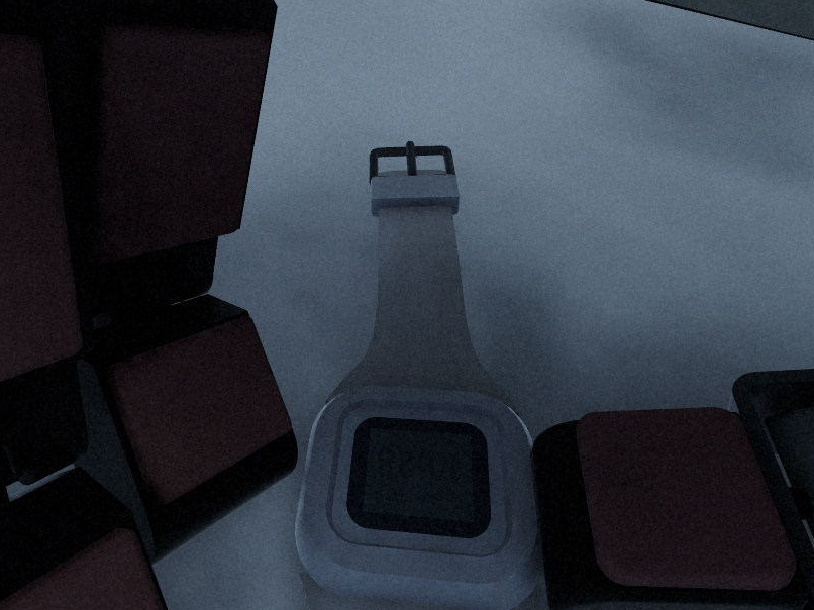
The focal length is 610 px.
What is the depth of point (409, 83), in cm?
30.6
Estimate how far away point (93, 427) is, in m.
0.081
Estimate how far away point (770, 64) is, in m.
0.422
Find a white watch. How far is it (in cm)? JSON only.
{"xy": [446, 549], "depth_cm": 8.3}
